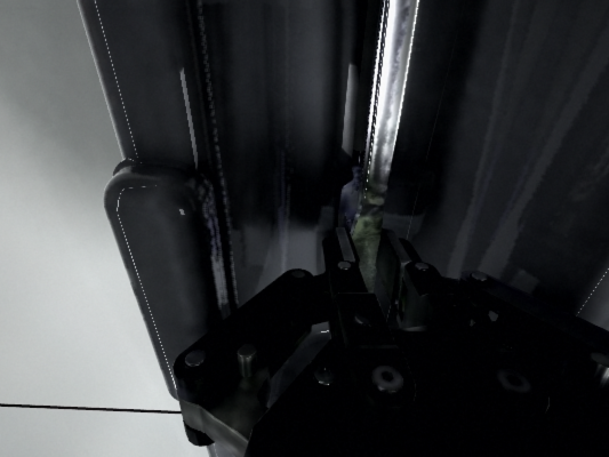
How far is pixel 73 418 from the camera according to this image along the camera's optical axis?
339 millimetres

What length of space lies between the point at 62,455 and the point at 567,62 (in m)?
0.601

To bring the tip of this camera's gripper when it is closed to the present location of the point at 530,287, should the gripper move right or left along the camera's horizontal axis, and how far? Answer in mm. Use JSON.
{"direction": "right", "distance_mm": 53}

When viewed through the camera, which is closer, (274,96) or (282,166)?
(274,96)

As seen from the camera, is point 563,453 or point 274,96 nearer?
point 563,453

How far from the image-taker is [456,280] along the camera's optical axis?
0.406ft

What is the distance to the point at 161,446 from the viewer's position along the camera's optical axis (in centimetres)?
36.6

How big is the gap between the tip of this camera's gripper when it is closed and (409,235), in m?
0.038

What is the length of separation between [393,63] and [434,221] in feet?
0.298

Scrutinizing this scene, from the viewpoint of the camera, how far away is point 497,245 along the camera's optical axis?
13.6 cm

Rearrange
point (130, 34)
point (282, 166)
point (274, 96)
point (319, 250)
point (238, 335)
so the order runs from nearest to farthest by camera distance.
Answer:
point (130, 34) → point (238, 335) → point (274, 96) → point (282, 166) → point (319, 250)

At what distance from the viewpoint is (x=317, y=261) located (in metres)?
0.204

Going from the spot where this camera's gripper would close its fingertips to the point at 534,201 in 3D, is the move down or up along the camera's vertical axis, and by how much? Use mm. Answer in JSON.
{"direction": "up", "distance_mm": 19}

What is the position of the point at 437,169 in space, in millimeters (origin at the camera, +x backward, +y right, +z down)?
(-162, 66, -30)

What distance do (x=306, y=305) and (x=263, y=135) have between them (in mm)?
71

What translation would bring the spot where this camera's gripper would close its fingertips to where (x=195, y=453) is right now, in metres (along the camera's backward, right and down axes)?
(-0.206, -0.162, 0.264)

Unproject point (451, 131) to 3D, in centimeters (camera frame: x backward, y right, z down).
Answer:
(-15.1, 6.9, -4.5)

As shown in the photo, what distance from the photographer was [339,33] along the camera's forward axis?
0.140 metres

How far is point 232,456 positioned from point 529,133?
196 millimetres

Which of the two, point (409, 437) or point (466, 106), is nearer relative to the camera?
point (409, 437)

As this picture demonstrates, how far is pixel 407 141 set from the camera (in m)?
0.163

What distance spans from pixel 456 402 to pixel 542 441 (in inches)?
0.60

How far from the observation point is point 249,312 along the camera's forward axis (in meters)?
0.096

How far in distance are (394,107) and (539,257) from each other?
0.243 ft

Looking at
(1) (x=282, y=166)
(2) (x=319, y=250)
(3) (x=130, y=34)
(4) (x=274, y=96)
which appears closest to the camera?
(3) (x=130, y=34)

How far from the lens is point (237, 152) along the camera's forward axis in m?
0.096

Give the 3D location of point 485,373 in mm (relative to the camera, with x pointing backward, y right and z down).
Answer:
(-69, 38, 31)
